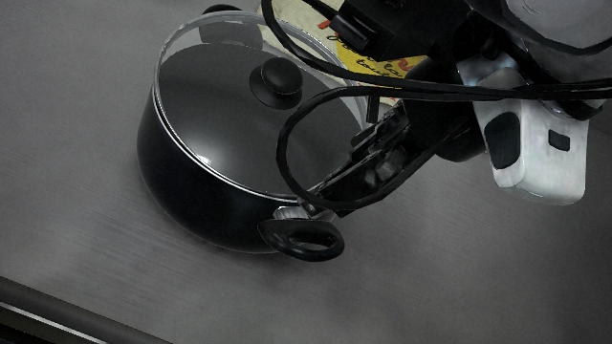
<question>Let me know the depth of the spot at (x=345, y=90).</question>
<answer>Roughly 35.6 cm</answer>
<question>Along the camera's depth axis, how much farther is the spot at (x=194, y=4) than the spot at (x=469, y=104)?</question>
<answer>Roughly 62.0 cm</answer>
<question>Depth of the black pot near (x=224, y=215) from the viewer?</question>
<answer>Roughly 68.8 cm</answer>
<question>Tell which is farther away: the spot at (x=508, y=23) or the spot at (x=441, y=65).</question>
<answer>The spot at (x=441, y=65)</answer>
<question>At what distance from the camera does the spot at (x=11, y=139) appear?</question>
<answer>Roughly 73.2 cm</answer>
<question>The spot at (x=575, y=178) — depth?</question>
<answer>Roughly 41.9 cm</answer>
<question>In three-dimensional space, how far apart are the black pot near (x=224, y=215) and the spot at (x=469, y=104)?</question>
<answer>Roughly 31.9 cm</answer>
